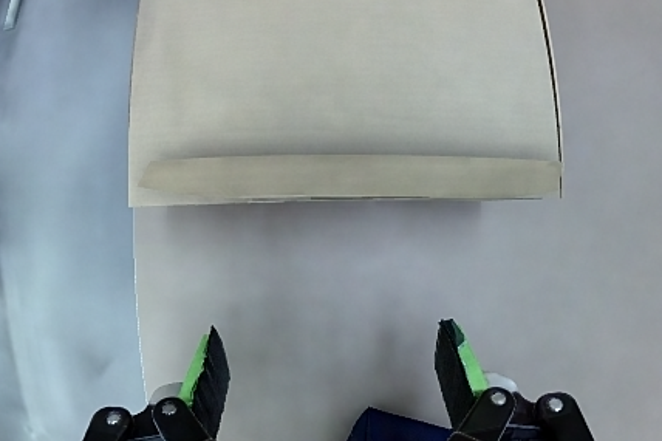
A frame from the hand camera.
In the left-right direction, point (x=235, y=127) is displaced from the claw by four centimetres to the left.
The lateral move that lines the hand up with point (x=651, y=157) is twenty-six centimetres to the right.
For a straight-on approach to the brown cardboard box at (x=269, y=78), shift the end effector three centimetres to the left and ten centimetres up.
